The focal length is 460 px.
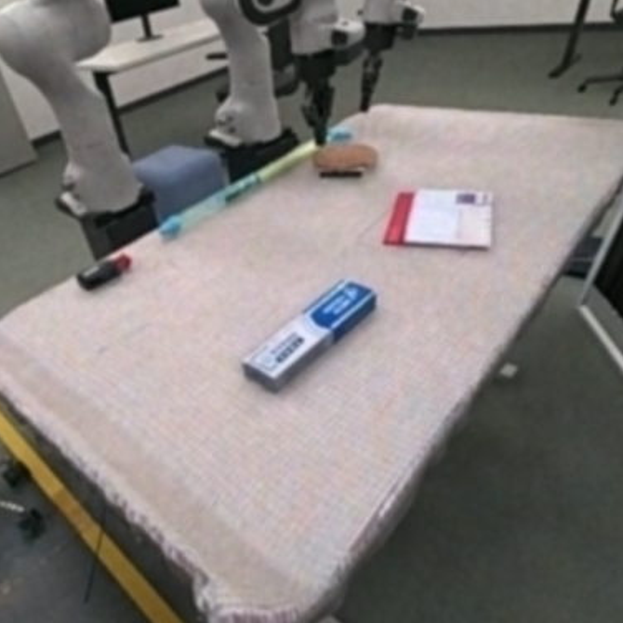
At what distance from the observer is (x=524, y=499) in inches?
48.47

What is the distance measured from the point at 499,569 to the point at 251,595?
92.1 centimetres

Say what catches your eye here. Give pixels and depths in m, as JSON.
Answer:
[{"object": "long blue green toy", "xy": [255, 179], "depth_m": 1.111}, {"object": "tablecloth", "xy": [295, 544], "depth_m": 0.418}]

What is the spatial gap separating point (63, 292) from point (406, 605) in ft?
3.29

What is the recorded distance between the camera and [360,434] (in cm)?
52.8

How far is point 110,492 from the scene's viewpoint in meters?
0.46

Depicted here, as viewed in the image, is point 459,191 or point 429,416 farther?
point 459,191

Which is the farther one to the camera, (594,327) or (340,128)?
(594,327)

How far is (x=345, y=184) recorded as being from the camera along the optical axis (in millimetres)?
1110

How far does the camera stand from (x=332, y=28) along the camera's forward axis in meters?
0.90

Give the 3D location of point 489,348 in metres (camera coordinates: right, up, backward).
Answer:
(0.219, -0.060, -0.646)

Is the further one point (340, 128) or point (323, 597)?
point (340, 128)

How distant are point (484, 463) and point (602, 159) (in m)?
0.77

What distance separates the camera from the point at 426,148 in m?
1.25

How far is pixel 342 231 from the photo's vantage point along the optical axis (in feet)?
3.06

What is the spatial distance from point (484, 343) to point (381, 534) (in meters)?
0.30

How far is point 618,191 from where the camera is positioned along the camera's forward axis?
1127mm

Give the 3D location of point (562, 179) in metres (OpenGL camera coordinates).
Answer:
(0.471, 0.241, -1.055)
